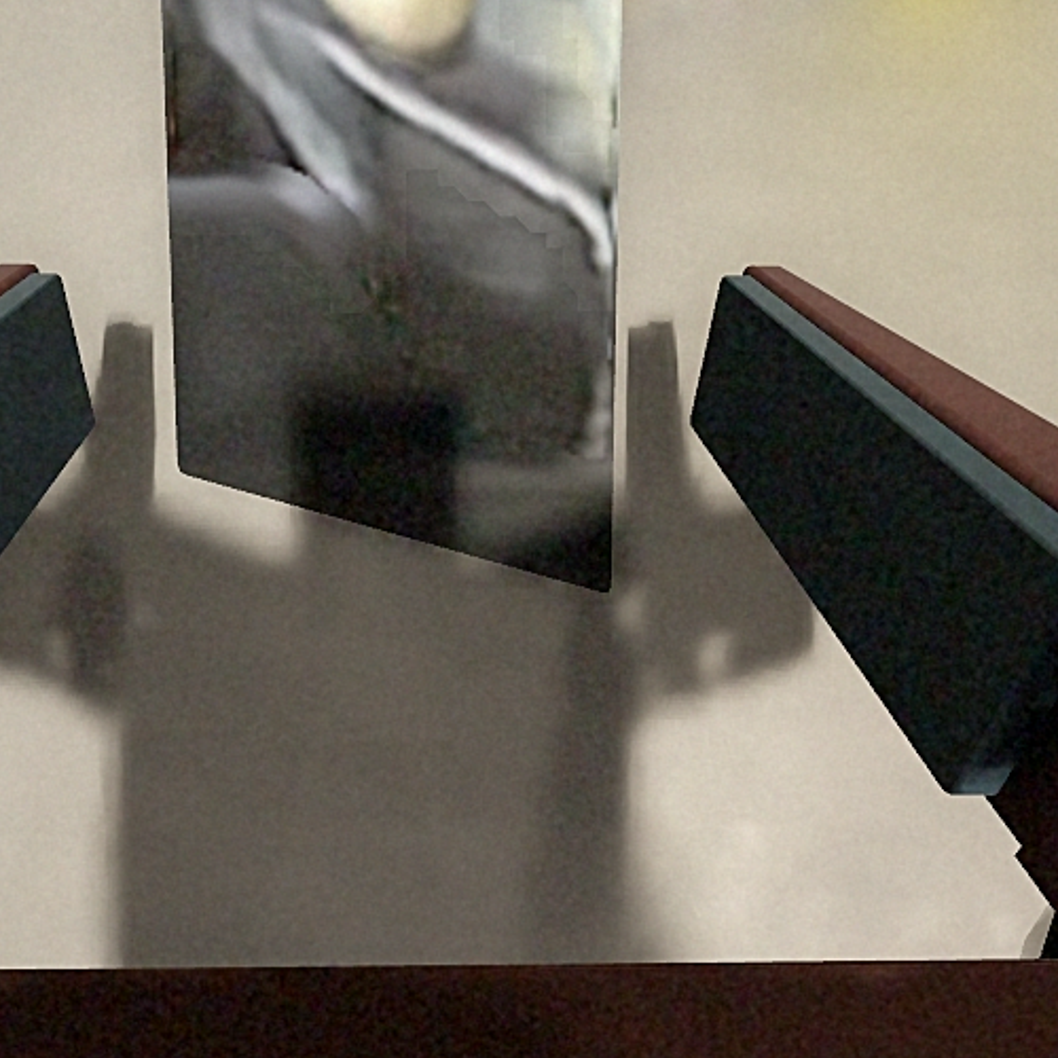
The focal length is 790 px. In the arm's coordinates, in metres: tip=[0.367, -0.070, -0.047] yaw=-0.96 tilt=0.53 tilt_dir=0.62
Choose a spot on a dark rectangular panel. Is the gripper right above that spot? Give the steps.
Dark rectangular panel: pixel (356, 271)
Going straight down, the gripper lands at: (396, 345)
Gap right in the image: about -0.006 m
Gap up in the image: about 0.012 m
Image right, in the arm's axes = (cos(yaw), sin(yaw)) = (cos(-0.96), sin(-0.96)) = (0.574, -0.819)
Image up, in the arm's axes = (-sin(yaw), cos(yaw)) = (0.819, 0.574)
Move = gap right * image right + gap up * image up = -0.006 * (0.574, -0.819) + 0.012 * (0.819, 0.574) = (0.006, 0.012) m
New position = tip + move = (0.367, -0.070) + (0.006, 0.012) = (0.373, -0.058) m
Distance to move = sqrt(0.006^2 + 0.012^2) = 0.013 m
Lined up (within 0.02 m)? 0.013 < 0.02, so yes
